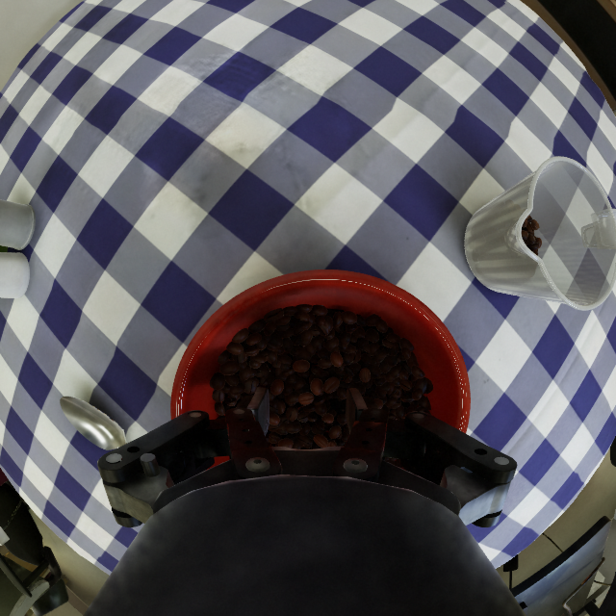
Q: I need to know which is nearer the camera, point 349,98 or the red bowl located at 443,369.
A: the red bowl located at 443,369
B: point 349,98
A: A
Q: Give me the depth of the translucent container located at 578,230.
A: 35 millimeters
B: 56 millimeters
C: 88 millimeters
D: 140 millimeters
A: D
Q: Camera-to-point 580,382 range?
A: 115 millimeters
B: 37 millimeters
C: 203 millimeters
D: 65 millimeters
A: C
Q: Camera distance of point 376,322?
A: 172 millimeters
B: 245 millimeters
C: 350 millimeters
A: A
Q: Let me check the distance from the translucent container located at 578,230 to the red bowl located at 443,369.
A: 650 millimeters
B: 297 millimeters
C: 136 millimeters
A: C
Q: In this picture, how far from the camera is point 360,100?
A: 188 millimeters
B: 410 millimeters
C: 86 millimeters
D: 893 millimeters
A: A
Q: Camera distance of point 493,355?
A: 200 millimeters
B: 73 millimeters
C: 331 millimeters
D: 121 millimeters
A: A
